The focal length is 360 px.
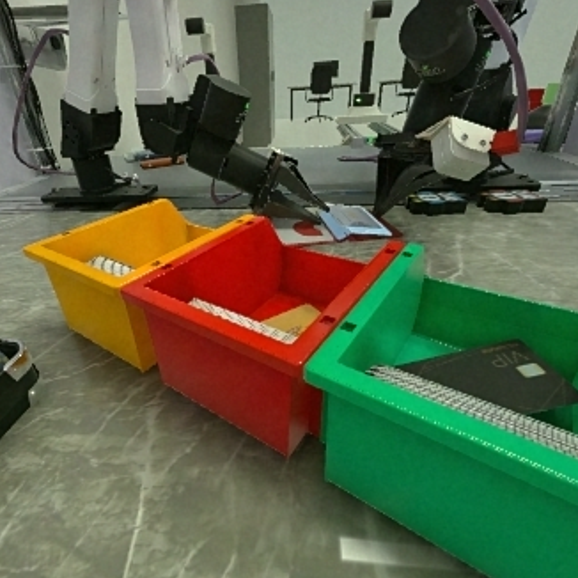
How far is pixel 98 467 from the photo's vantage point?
18.3 cm

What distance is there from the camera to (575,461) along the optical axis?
0.11m

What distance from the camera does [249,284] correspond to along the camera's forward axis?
29.4 cm

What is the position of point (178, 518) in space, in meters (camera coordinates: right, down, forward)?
(-0.055, 0.110, 0.164)

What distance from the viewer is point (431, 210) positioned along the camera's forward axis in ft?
1.70

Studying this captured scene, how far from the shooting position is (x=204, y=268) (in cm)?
24.2

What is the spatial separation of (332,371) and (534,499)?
7.3 cm

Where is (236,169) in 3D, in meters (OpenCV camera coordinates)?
(-0.078, -0.162, 0.478)

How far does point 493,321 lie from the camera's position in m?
0.26

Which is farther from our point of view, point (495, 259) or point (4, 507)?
point (495, 259)

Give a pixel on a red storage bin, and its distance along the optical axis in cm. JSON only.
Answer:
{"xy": [259, 405], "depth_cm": 18.3}

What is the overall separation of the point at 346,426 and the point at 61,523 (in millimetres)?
145

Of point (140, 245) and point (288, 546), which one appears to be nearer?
point (288, 546)

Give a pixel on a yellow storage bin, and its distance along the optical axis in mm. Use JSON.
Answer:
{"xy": [124, 328], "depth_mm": 229}

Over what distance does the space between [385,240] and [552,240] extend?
182 millimetres

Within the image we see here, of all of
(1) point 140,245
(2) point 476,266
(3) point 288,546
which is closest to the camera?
(3) point 288,546

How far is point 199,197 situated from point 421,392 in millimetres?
556

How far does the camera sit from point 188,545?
15.5 cm

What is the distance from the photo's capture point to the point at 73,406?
0.22m
